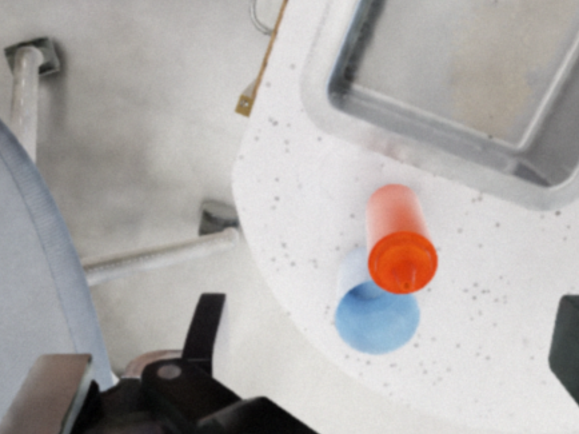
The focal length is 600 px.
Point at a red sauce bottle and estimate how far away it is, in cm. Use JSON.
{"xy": [399, 270], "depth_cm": 29.0}
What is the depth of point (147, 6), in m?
0.861
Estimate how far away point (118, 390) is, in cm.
11.8
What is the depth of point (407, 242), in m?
0.295
